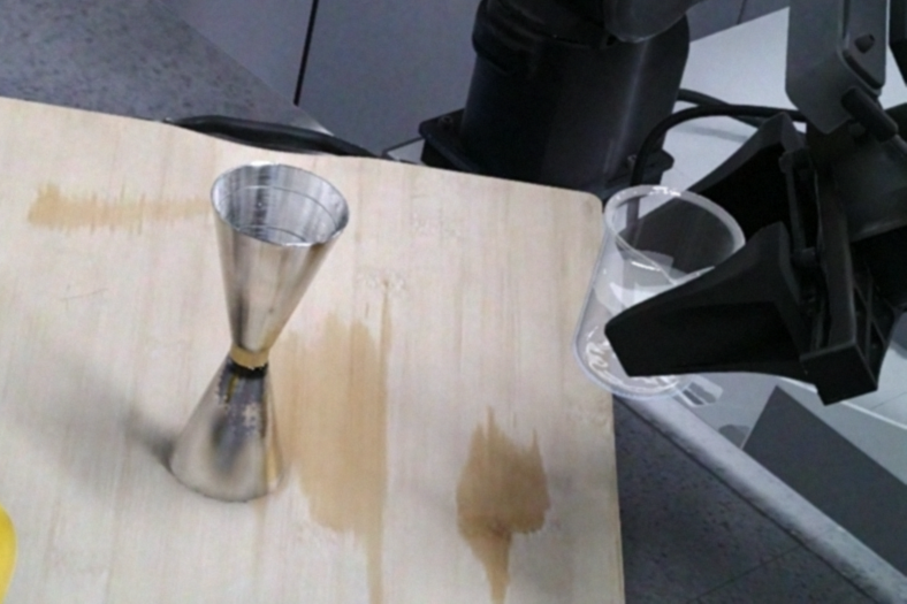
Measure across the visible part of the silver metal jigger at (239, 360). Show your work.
Physical span ≈ 12.1 cm
Opposite edges: (206, 495), (289, 165)
Span in the image = √((289 − 206)² + (495 − 165)²) = 340 px
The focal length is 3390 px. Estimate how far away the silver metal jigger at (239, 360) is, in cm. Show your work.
Distance = focal length × physical span ÷ span in the image = 3390 × 12.1 ÷ 340 = 120.6 cm
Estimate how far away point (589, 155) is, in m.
1.540
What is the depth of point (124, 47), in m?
1.443
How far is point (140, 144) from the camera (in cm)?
134.9
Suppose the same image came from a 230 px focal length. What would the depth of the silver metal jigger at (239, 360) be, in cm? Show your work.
Distance = focal length × physical span ÷ span in the image = 230 × 12.1 ÷ 340 = 8.2 cm
